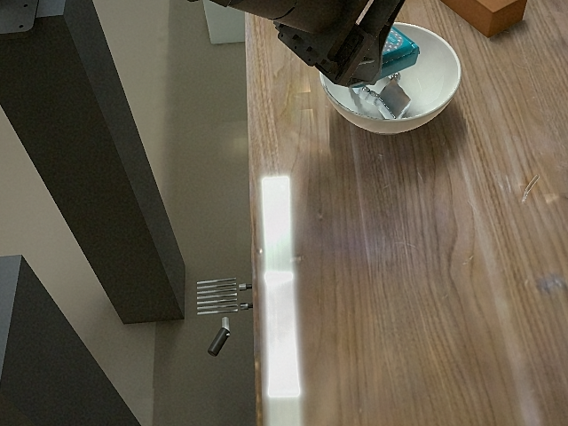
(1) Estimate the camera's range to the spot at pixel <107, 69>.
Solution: 43.9 inches
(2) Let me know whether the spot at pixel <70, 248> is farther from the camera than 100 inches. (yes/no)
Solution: no
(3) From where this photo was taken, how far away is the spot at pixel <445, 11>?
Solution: 33.8 inches
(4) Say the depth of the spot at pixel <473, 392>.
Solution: 23.3 inches
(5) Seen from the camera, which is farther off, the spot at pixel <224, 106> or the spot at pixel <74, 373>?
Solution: the spot at pixel <224, 106>
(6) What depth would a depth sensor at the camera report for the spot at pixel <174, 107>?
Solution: 78.7 inches
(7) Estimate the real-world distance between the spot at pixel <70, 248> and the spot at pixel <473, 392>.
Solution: 53.0 inches
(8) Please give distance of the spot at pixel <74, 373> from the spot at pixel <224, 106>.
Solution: 49.7 inches
